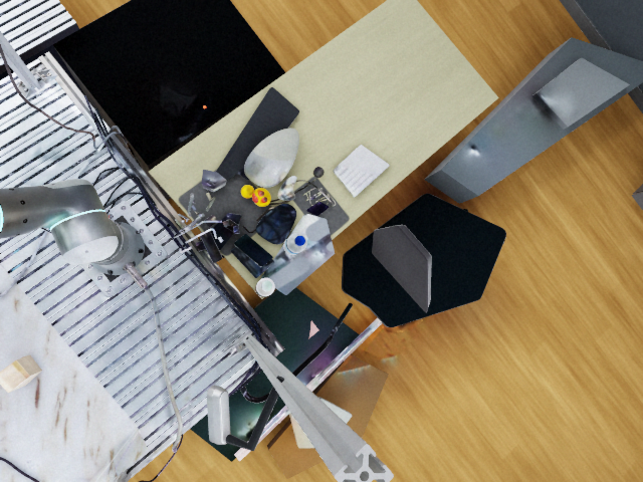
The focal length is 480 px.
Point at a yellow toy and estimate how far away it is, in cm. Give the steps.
Position in the image: (259, 197)
Edge pixels: (243, 186), (270, 202)
Span in pixels = sqrt((270 - 243)**2 + (202 - 186)**2) = 31 px
True span ~ 10.3 cm
Depth = focal length * true span / span in pixels = 480 * 10.3 / 31 = 159.5 cm
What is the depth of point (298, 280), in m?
1.617
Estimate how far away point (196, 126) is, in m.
1.700
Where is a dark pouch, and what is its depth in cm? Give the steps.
Position in the image: (278, 222)
Edge pixels: (266, 239), (289, 204)
Span in pixels = sqrt((289 - 266)**2 + (239 - 204)**2) = 42 px
True span ~ 14.4 cm
Depth = focal length * true span / span in pixels = 480 * 14.4 / 42 = 164.6 cm
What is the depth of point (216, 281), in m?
1.530
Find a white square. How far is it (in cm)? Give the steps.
Position in the image: (362, 173)
Edge pixels: (342, 184), (375, 154)
Span in pixels = sqrt((375 - 342)**2 + (184 - 154)**2) = 45 px
True span ~ 16.7 cm
Depth = focal length * true span / span in pixels = 480 * 16.7 / 45 = 178.1 cm
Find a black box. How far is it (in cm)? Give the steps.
Position in the image: (262, 259)
Edge pixels: (239, 238), (267, 262)
Span in pixels = sqrt((267 - 239)**2 + (262 - 238)**2) = 37 px
True span ~ 11.8 cm
Depth = focal length * true span / span in pixels = 480 * 11.8 / 37 = 153.1 cm
